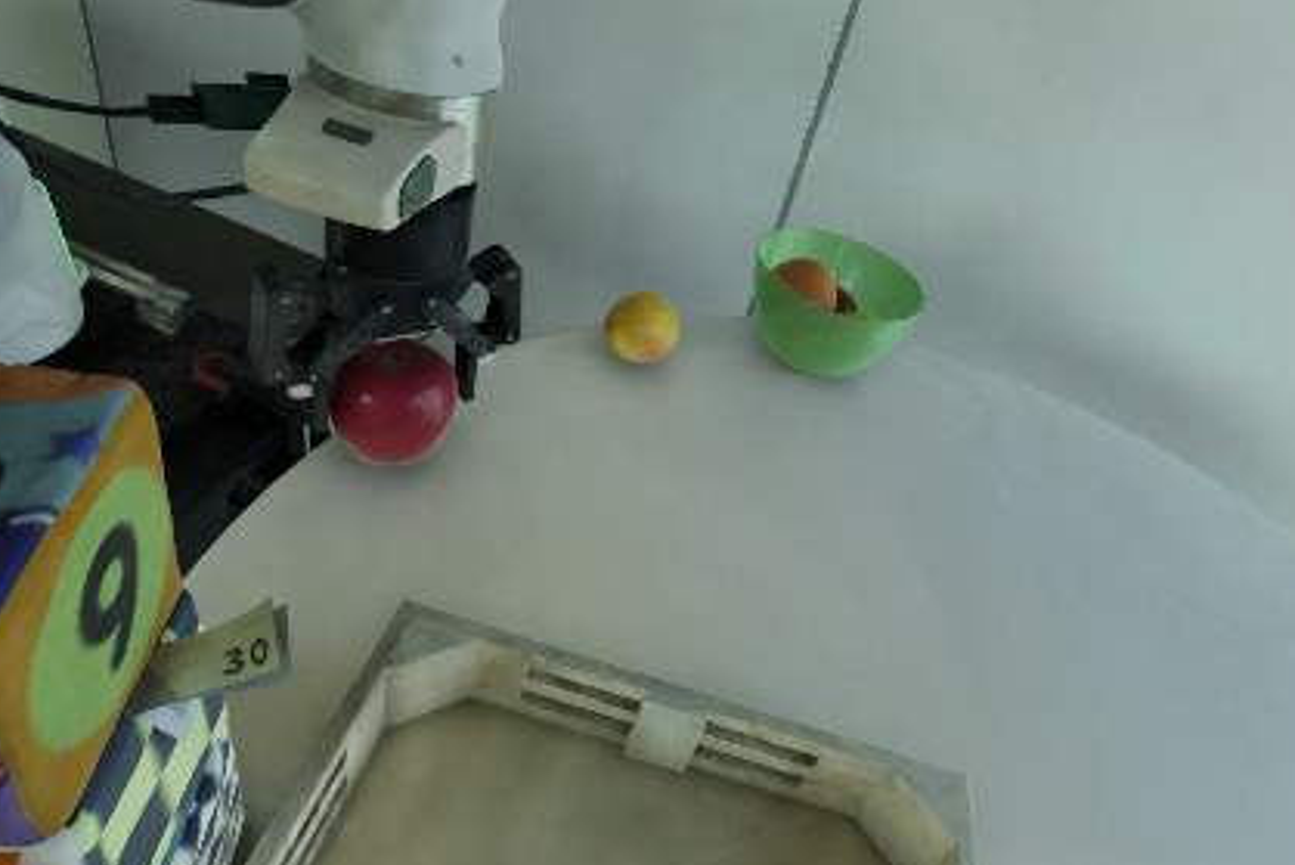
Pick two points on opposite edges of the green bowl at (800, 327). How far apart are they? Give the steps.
Actual size ≈ 15.2 cm
Opposite edges: (755, 302), (926, 302)
Apparent size = 926 - 755 = 171 px
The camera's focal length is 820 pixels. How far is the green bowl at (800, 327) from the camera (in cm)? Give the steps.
Distance from the camera = focal length · actual size / apparent size = 820 · 15.2 / 171 = 72.9 cm
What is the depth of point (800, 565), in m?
0.55
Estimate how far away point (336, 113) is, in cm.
35.8
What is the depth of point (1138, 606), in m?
0.60
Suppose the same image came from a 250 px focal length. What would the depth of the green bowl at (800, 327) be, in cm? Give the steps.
Distance from the camera = focal length · actual size / apparent size = 250 · 15.2 / 171 = 22.2 cm
